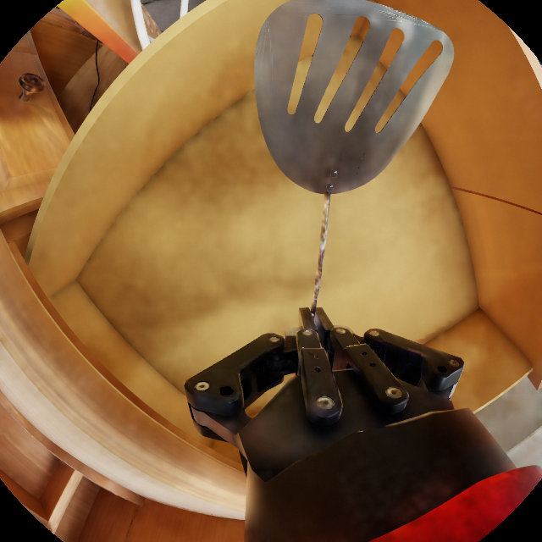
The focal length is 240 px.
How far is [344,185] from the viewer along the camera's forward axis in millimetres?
112

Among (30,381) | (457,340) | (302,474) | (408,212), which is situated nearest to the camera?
(302,474)

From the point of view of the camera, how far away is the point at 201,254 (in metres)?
0.20

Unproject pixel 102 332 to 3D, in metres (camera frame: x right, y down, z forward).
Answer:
(-0.218, 0.079, 0.242)

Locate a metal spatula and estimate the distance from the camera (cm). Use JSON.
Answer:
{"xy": [356, 160], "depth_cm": 10.0}

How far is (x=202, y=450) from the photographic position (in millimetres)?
139

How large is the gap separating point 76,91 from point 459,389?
817 mm

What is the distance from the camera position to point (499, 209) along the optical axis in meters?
0.10

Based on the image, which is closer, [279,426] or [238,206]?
[279,426]

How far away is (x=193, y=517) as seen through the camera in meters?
0.16

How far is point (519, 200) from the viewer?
7.9 cm

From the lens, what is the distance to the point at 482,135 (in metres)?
0.08

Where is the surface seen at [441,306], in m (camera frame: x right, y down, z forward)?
(0.181, 0.038, 0.202)

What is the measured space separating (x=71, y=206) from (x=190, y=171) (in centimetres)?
9.9

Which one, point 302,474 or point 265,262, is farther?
point 265,262

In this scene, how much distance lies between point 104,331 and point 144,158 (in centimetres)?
23.1

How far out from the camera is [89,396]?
77 mm

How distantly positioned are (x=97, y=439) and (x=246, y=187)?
0.20m
